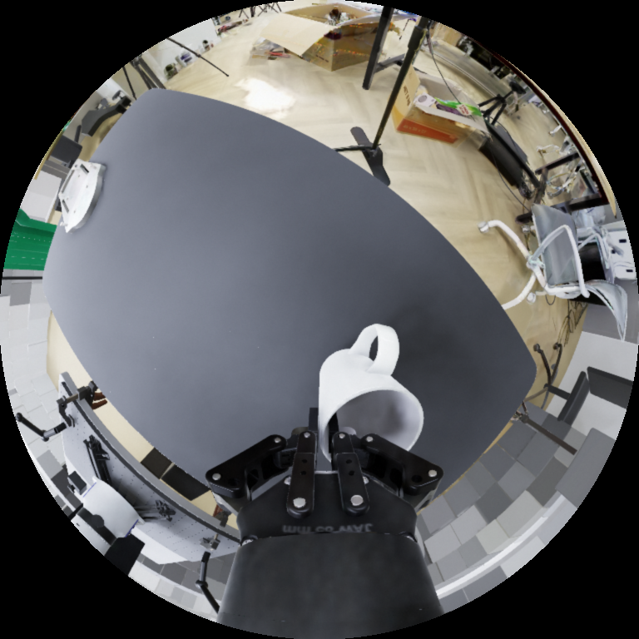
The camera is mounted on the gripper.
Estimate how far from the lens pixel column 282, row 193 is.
286 mm
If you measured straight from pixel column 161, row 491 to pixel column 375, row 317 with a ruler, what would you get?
607 mm
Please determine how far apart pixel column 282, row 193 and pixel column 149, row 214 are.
250 mm
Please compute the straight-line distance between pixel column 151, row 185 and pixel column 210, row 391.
395 mm
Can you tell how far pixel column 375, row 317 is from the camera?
312 mm
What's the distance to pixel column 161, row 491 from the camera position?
309 mm
